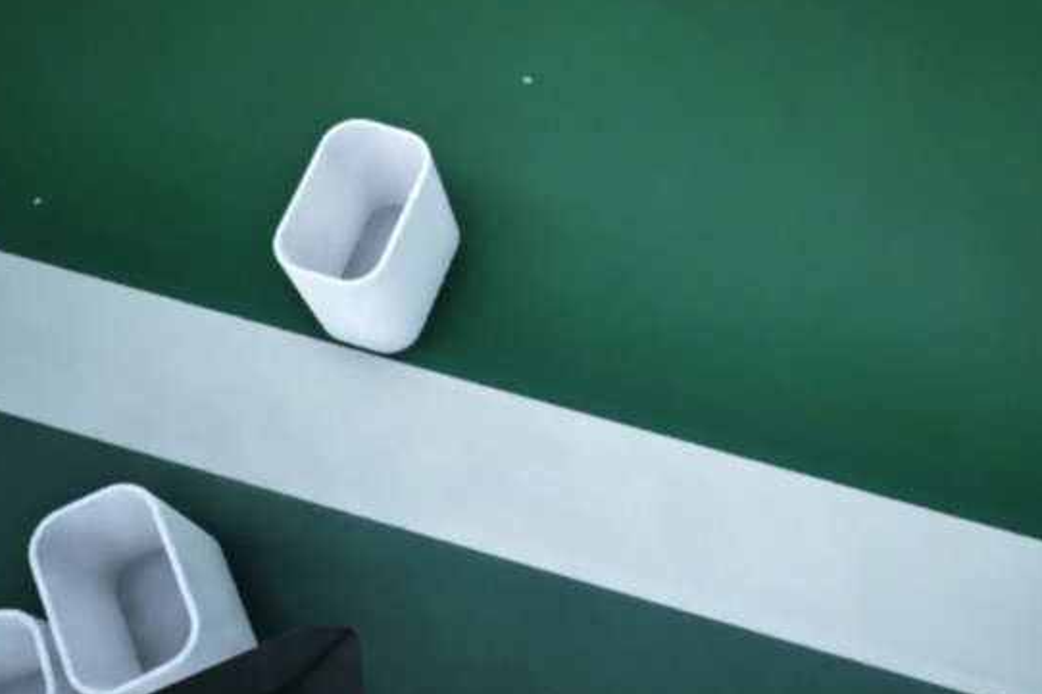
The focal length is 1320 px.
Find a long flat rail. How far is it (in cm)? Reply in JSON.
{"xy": [891, 568], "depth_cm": 31.6}
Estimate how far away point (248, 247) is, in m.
0.350
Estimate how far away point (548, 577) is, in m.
0.315
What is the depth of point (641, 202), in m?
0.357
